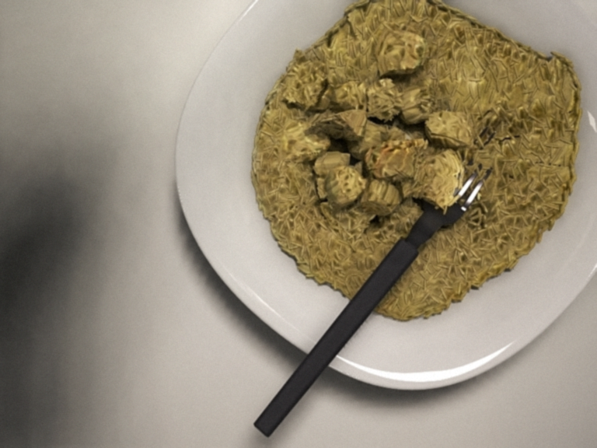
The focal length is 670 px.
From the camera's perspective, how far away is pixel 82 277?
1.186ft

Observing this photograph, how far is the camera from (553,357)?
35.0 cm

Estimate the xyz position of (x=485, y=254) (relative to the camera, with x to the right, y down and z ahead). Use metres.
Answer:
(0.095, 0.016, 0.337)

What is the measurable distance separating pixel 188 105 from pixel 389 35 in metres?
0.11

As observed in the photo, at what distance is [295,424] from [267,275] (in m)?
0.09

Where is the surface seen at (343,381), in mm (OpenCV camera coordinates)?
(24, 84, 354)

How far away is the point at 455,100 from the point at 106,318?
0.717 feet

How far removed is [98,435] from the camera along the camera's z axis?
358 mm

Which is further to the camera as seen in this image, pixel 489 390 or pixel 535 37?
pixel 489 390

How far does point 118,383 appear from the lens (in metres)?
0.36

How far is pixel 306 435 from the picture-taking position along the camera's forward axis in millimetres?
354

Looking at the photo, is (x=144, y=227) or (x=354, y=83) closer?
(x=354, y=83)

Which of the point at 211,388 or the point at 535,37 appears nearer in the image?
the point at 535,37

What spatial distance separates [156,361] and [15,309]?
82 mm

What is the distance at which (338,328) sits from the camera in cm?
31.1

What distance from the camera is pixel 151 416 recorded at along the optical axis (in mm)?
357

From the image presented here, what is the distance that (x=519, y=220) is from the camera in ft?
1.10

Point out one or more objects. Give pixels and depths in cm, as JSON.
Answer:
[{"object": "black handled fork", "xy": [400, 250], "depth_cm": 32.2}]
